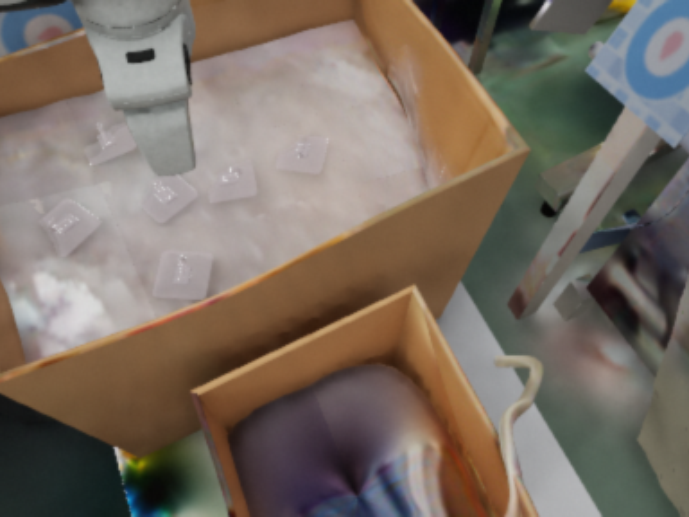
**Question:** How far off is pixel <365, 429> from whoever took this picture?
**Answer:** 649 mm

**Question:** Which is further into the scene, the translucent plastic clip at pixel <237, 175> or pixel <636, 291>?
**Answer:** pixel <636, 291>

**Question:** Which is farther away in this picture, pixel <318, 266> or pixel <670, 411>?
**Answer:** pixel <670, 411>

